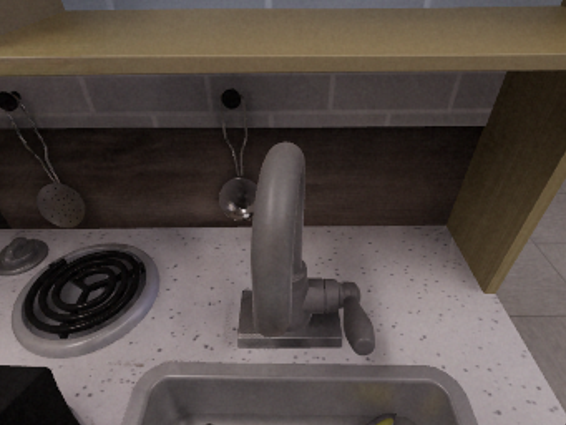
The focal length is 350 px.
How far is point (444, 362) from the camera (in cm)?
29.5
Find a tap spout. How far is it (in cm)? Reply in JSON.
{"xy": [281, 221], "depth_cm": 15.6}
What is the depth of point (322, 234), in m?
0.419
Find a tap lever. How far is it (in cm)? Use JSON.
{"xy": [359, 337], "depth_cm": 24.5}
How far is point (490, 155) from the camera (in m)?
0.337
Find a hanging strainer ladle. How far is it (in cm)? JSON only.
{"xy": [77, 203], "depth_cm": 39.4}
